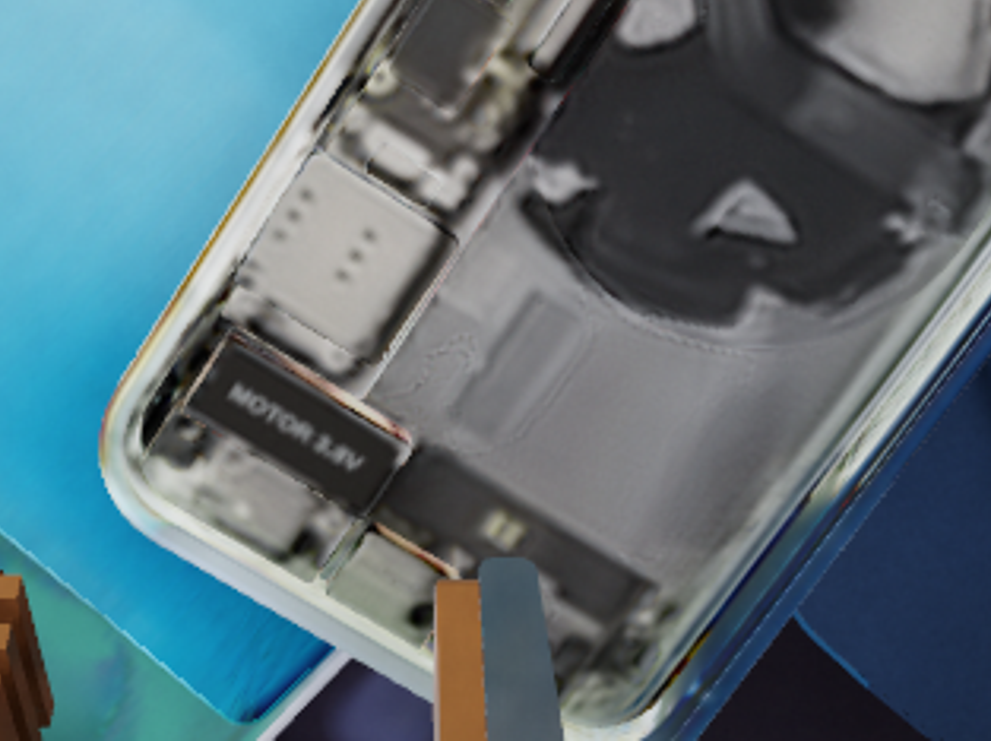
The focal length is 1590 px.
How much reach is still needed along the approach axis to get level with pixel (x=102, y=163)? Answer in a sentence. That'd be 61mm.
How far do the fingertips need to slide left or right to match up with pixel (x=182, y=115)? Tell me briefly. Maybe 10mm to the left.
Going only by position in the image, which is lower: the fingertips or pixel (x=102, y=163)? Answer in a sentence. In the image, the fingertips appear lower than pixel (x=102, y=163).
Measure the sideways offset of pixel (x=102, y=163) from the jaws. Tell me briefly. About 19mm to the left.
